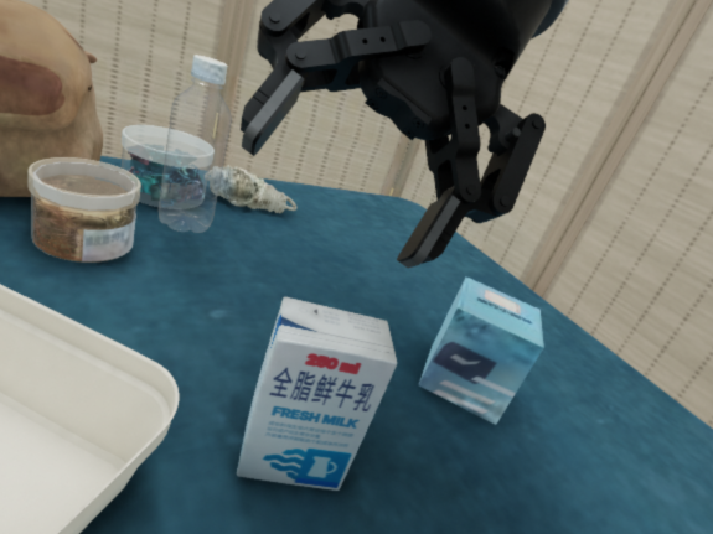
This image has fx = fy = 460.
the brown plush capybara at pixel (32, 63) depth value = 37.5 cm
the brown jar at pixel (72, 240) depth estimate = 39.0 cm
distance camera to the clear plastic bottle at pixel (212, 122) = 45.6 cm
